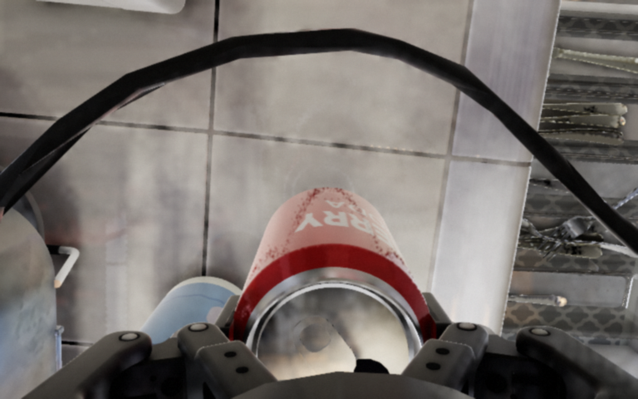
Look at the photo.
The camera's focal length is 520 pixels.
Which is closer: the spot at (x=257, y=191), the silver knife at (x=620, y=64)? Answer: The spot at (x=257, y=191).
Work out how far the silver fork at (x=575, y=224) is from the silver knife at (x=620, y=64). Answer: Roughly 17 centimetres.
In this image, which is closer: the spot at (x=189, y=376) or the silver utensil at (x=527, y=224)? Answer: The spot at (x=189, y=376).
